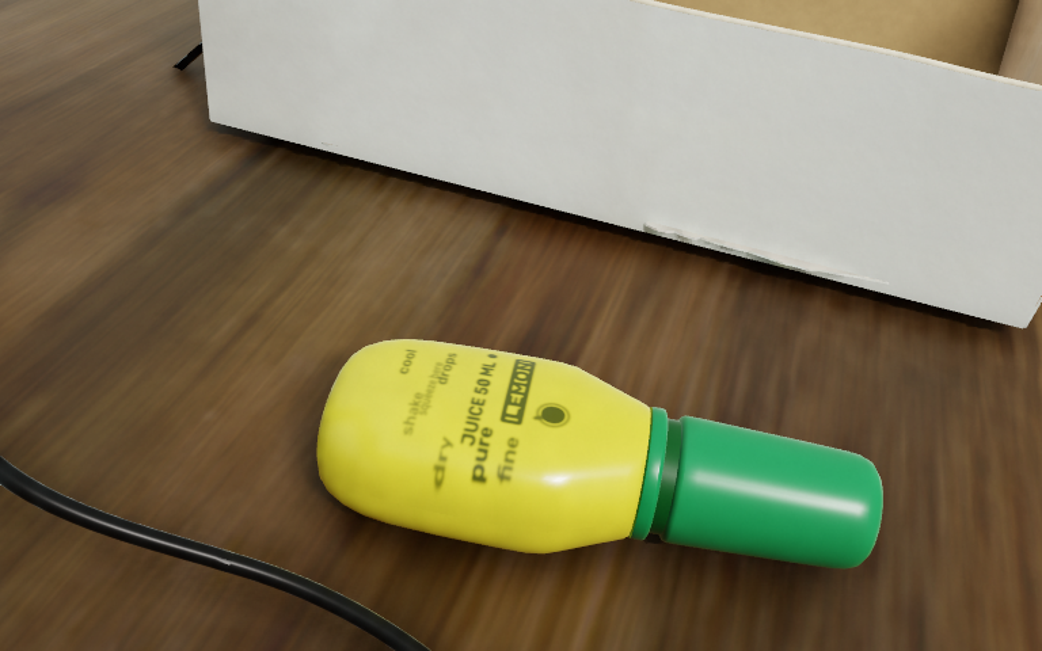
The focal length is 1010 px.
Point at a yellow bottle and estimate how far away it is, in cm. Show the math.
Pixel: (483, 431)
Endpoints: (323, 413), (675, 484)
Size in pixels = √((675 - 323)² + (484 - 413)²) = 359 px
Actual size ≈ 6.1 cm
Distance = focal length × actual size / size in pixels = 1010 × 6.1 / 359 = 17.2 cm
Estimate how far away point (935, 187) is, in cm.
23.7
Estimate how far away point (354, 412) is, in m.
0.172
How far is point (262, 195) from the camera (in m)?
0.271
